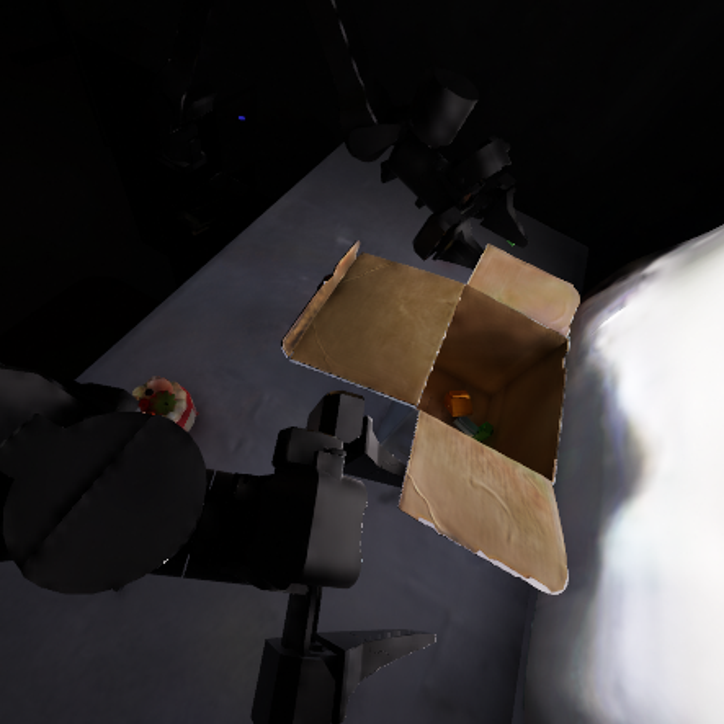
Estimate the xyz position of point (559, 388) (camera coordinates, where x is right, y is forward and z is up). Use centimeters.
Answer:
(21.2, 38.7, -2.7)

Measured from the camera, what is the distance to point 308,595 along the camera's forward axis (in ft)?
0.687

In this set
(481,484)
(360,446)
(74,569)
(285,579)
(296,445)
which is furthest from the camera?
(481,484)

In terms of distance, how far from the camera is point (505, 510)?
27.1 centimetres

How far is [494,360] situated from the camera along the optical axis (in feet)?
1.626

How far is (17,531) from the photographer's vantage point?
0.111 meters

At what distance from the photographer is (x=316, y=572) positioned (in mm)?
153

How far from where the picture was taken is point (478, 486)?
0.915ft

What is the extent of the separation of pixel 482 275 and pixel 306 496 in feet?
1.137

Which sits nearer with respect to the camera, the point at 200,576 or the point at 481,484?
the point at 200,576

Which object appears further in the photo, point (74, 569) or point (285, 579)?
point (285, 579)

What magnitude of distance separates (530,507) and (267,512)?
20.7 cm

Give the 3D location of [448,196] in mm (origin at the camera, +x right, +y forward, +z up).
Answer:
(110, 449, 209)

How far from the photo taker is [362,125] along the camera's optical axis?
17.39 inches

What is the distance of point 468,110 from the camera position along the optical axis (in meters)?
0.399

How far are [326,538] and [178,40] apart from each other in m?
0.640

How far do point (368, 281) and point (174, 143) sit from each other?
0.467 m
